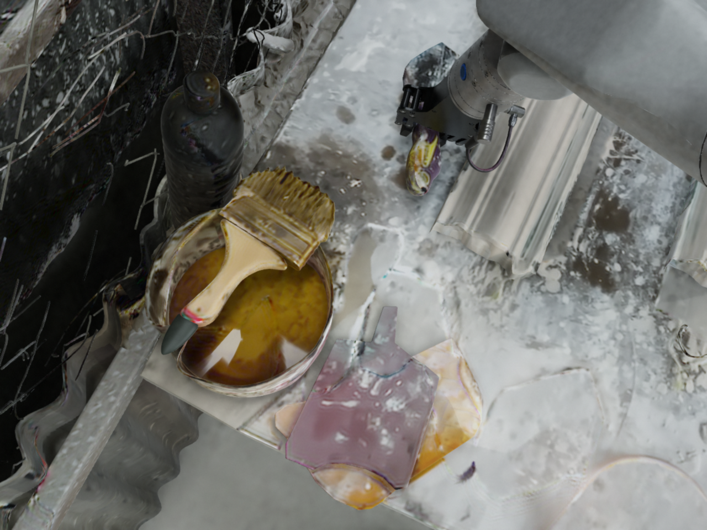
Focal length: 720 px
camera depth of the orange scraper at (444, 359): 67.7 cm.
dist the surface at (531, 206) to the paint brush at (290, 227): 25.5 cm.
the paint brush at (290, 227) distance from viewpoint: 62.6 cm.
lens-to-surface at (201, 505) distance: 129.8 cm.
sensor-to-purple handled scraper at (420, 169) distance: 69.7 cm.
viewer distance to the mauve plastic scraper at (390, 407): 65.3 cm.
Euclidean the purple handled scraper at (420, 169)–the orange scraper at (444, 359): 18.2 cm.
